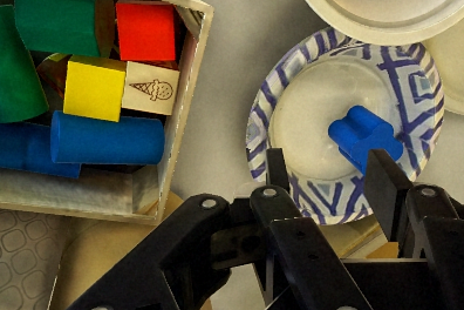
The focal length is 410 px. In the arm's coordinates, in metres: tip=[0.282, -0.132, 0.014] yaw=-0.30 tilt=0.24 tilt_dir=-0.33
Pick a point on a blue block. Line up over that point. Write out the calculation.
Blue block: at (357, 122)
Going straight down, the gripper lands at: (260, 100)
Error right in the image ≈ 0.078 m
Error up in the image ≈ -0.026 m
Image right, in the arm's axes = (cos(yaw), sin(yaw)) = (cos(-0.30), sin(-0.30)) = (0.955, -0.296)
Image up, in the arm's axes = (-sin(yaw), cos(yaw)) = (0.296, 0.955)
Move = error right × image right + error up × image up = 0.078 × (0.955, -0.296) + (-0.026) × (0.296, 0.955) = (0.067, -0.048) m
Goal = tip + move = (0.282, -0.132) + (0.067, -0.048) = (0.349, -0.180) m
Distance to move = √(0.067² + (-0.048)²) = 0.082 m
Lined up already (within 0.02 m)? 0.082 ≥ 0.02, so no
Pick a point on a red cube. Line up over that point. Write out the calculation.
Red cube: at (144, 29)
Going straight down, the gripper lands at: (260, 100)
Error right in the image ≈ -0.066 m
Error up in the image ≈ 0.045 m
Image right, in the arm's axes = (cos(yaw), sin(yaw)) = (cos(-0.30), sin(-0.30)) = (0.955, -0.296)
Image up, in the arm's axes = (-sin(yaw), cos(yaw)) = (0.296, 0.955)
Move = error right × image right + error up × image up = -0.066 × (0.955, -0.296) + 0.045 × (0.296, 0.955) = (-0.050, 0.063) m
Goal = tip + move = (0.282, -0.132) + (-0.050, 0.063) = (0.232, -0.069) m
Distance to move = √((-0.050)² + 0.063²) = 0.080 m
Lined up already (within 0.02 m)? 0.080 ≥ 0.02, so no
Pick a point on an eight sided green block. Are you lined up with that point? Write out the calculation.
Eight sided green block: at (77, 27)
Going straight down, the gripper lands at: (260, 100)
Error right in the image ≈ -0.099 m
Error up in the image ≈ 0.048 m
Image right, in the arm's axes = (cos(yaw), sin(yaw)) = (cos(-0.30), sin(-0.30)) = (0.955, -0.296)
Image up, in the arm's axes = (-sin(yaw), cos(yaw)) = (0.296, 0.955)
Move = error right × image right + error up × image up = -0.099 × (0.955, -0.296) + 0.048 × (0.296, 0.955) = (-0.080, 0.075) m
Goal = tip + move = (0.282, -0.132) + (-0.080, 0.075) = (0.202, -0.057) m
Distance to move = √((-0.080)² + 0.075²) = 0.110 m
Lined up (within 0.02 m)? 0.110 ≥ 0.02, so no
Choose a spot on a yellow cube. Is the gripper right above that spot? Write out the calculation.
Yellow cube: at (106, 76)
Going straight down, the gripper lands at: (260, 100)
Error right in the image ≈ -0.089 m
Error up in the image ≈ 0.022 m
Image right, in the arm's axes = (cos(yaw), sin(yaw)) = (cos(-0.30), sin(-0.30)) = (0.955, -0.296)
Image up, in the arm's axes = (-sin(yaw), cos(yaw)) = (0.296, 0.955)
Move = error right × image right + error up × image up = -0.089 × (0.955, -0.296) + 0.022 × (0.296, 0.955) = (-0.078, 0.047) m
Goal = tip + move = (0.282, -0.132) + (-0.078, 0.047) = (0.204, -0.085) m
Distance to move = √((-0.078)² + 0.047²) = 0.091 m
Lined up (within 0.02 m)? 0.091 ≥ 0.02, so no
